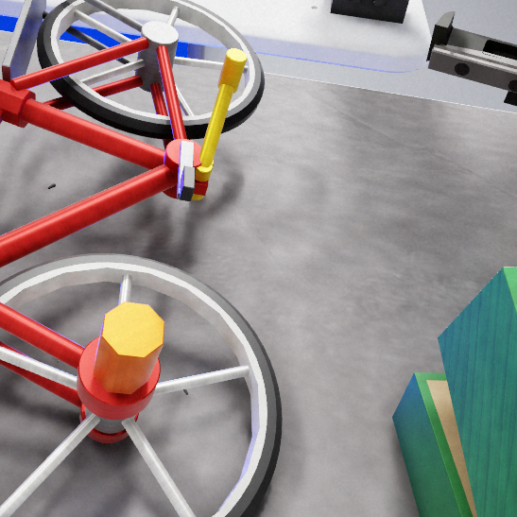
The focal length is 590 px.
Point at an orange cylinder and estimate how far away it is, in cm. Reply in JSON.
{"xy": [129, 365], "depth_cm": 13.4}
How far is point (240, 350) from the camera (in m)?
0.187
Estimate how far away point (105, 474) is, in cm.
16.7
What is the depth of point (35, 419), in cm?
17.8
